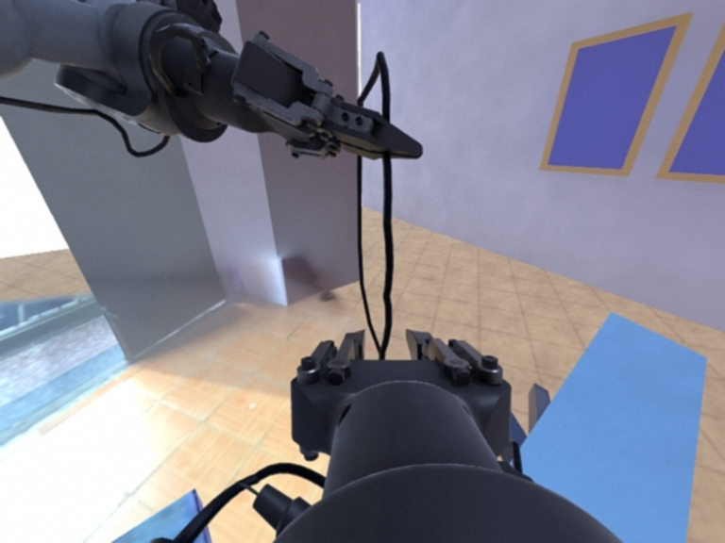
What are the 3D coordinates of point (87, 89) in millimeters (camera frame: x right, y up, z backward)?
(-227, 150, -222)

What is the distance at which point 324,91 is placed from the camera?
6.71 inches

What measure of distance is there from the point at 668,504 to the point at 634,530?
0.037 meters

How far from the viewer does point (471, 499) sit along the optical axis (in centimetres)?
3.4

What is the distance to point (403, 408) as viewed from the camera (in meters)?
0.072

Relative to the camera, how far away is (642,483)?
192 mm

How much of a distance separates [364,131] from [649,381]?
367mm

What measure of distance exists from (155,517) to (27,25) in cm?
32.5

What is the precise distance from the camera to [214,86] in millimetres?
190

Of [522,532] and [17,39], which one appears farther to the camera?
[17,39]

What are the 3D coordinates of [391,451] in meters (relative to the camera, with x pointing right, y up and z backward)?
(0.006, -0.039, -0.058)

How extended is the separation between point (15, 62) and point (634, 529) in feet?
1.647

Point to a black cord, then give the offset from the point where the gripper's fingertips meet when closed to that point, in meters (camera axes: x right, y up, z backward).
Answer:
(388,203), offset (-0.002, 0.099, 0.048)

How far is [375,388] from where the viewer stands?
0.088 meters

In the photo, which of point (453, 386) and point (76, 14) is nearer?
point (453, 386)

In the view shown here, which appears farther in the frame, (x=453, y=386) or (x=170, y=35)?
(x=170, y=35)

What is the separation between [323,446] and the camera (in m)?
0.100

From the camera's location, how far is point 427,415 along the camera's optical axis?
2.73 inches
